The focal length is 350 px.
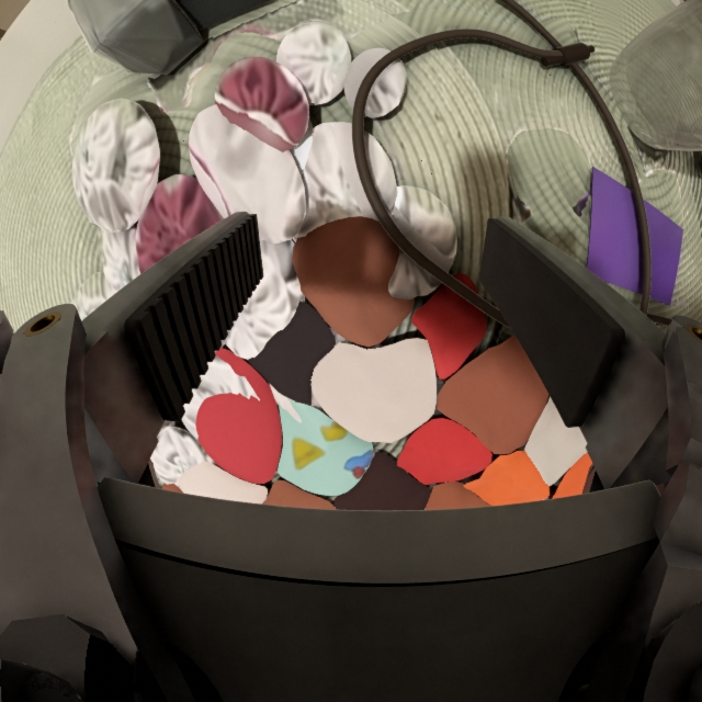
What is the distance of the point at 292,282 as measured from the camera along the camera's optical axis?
16.0 cm

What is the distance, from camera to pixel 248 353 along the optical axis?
17.1 cm

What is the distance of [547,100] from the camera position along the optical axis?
0.14 meters

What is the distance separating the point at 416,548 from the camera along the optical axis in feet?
0.06

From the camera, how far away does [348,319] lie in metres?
0.16

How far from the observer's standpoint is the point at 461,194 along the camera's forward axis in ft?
0.51

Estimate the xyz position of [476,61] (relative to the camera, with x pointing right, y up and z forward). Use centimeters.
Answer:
(6.8, 15.7, 13.4)

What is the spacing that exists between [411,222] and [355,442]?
119mm

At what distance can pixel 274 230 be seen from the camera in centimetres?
14.4

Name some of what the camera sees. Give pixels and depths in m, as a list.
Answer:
- dark brown cable (559, 52): 0.118 m
- pink fabric flower (264, 81): 0.124 m

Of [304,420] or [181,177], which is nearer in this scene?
[181,177]

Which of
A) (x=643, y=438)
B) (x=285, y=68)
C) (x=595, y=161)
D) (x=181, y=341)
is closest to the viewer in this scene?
(x=643, y=438)

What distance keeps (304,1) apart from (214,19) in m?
0.05

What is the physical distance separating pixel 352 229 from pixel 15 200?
0.838 ft

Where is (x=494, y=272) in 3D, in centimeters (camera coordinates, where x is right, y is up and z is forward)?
(3.9, 2.2, 8.9)

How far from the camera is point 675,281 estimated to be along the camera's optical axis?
159 millimetres

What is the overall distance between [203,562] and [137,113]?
20.3cm

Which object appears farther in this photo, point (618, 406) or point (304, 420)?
point (304, 420)
